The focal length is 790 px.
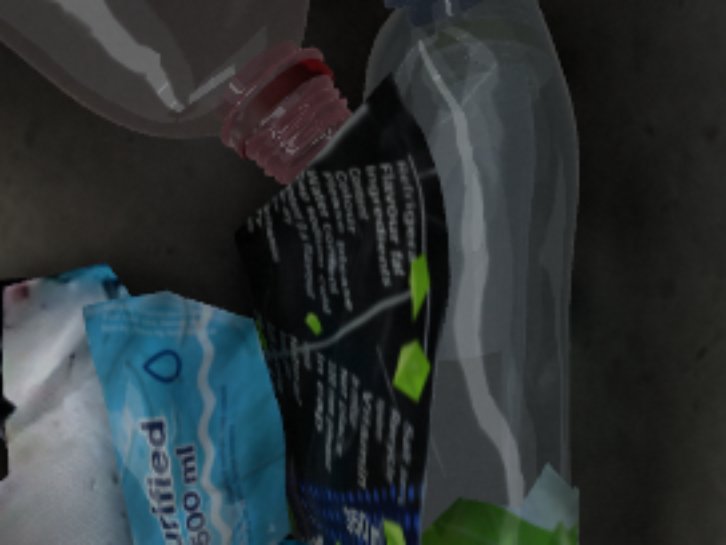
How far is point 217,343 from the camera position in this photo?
0.20 m

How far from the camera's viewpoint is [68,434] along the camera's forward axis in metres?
0.21

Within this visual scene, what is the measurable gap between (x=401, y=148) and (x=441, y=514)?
0.09 m

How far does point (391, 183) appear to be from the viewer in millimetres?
176

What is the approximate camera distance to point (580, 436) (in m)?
0.21

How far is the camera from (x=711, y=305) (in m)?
0.20

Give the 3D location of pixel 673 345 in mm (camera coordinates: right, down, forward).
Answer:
(78, 19, 202)

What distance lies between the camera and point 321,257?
192 millimetres

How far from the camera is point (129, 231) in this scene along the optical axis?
0.23 m

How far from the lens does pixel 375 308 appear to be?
6.94 inches

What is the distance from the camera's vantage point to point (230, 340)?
7.75 inches

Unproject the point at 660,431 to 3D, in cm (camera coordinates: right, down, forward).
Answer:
(7.4, 4.1, 19.9)

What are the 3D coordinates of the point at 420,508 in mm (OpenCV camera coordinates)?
(11, 46, 151)
